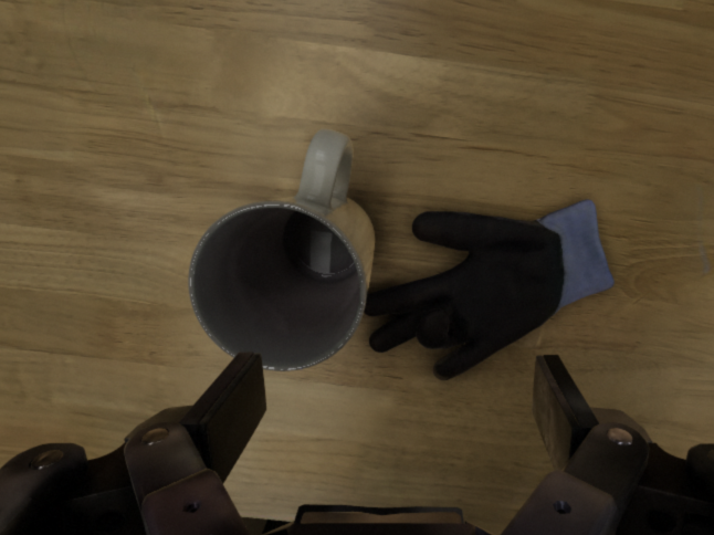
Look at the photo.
### Using the camera on the wrist, should the hand be nudged up or down to point right at point (177, 398)?
Down.

### In this picture, the black glove @ (525, 260) is left of the gripper or right?
Right.

### What's the horizontal offset of the white mug @ (298, 255) from the tool tip in this view? A rough figure will do.
Left by 3 inches.

### To get my fingers lined up with point (177, 398), which way and how far do I move sideways? A rough figure will do.
Left by 8 inches.

### How far does the TCP still need to travel forward to reach the level of the black glove @ (525, 260)? A rough figure will do.
7 inches.

